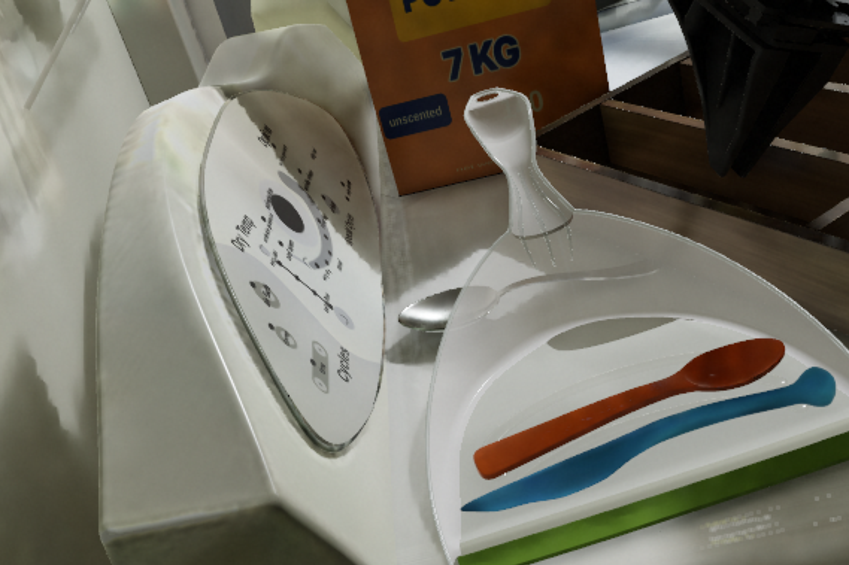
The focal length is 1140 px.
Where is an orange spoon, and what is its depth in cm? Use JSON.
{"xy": [539, 439], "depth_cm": 54.2}
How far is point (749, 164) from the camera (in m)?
0.637
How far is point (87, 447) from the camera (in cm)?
114.3
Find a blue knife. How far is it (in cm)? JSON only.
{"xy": [591, 461], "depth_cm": 52.3}
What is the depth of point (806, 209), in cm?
64.3
